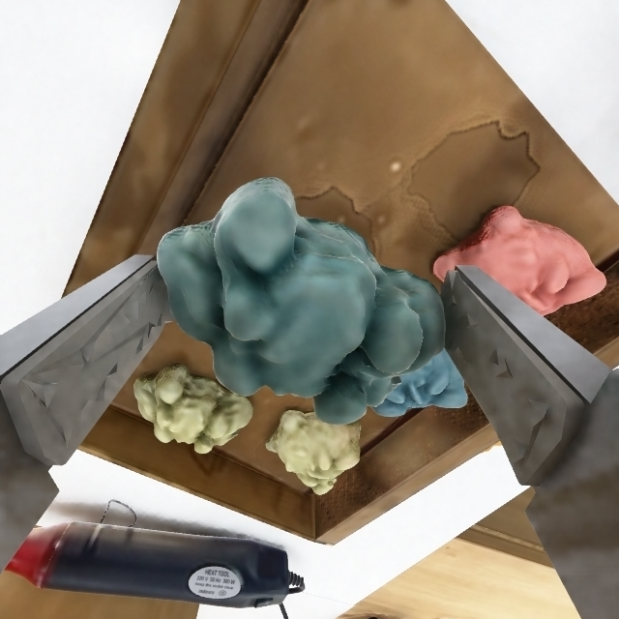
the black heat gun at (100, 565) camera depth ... 247mm.
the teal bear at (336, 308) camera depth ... 50mm.
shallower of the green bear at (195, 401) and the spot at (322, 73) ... The spot at (322, 73).
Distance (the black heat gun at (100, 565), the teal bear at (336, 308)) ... 321mm.
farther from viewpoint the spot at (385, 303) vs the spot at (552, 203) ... The spot at (552, 203).
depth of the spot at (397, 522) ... 295mm.
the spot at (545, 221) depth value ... 127mm.
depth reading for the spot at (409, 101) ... 107mm.
